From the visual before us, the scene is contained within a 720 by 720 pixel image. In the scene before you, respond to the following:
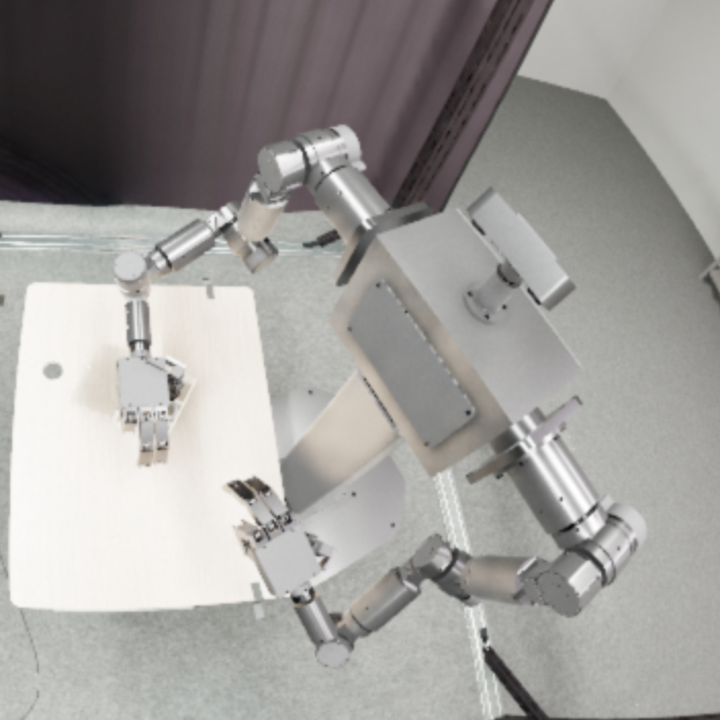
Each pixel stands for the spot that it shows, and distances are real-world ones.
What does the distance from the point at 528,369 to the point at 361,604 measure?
1.718ft

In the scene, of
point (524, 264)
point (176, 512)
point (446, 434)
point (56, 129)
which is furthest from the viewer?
point (56, 129)

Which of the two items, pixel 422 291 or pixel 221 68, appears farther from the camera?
pixel 221 68

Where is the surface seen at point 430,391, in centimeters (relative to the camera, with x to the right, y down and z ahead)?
(9.9, 4.5, 77.9)

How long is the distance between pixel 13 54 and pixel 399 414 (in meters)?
1.77

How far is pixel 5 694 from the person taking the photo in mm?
1224

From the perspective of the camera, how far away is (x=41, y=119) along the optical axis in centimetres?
169.5

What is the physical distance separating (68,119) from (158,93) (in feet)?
1.21

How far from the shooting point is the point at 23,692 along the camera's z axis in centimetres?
125.2

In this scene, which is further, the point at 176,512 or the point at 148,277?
the point at 176,512

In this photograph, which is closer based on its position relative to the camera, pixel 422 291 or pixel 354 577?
pixel 422 291

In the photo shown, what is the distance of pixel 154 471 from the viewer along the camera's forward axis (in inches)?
44.98

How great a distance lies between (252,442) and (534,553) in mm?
1411

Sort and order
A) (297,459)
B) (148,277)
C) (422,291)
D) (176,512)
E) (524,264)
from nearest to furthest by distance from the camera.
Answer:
(524,264), (422,291), (148,277), (176,512), (297,459)

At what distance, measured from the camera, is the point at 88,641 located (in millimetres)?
1410

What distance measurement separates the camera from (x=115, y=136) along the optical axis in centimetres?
186.3

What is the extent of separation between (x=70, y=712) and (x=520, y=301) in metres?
1.63

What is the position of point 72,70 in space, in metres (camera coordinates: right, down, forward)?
(-0.990, -0.998, 1.562)

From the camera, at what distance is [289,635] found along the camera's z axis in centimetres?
165.5

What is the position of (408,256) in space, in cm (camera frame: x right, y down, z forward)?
(6.7, -13.9, 75.1)

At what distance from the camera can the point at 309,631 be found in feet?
3.00

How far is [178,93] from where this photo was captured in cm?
180.4

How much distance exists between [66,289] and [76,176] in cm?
100.4
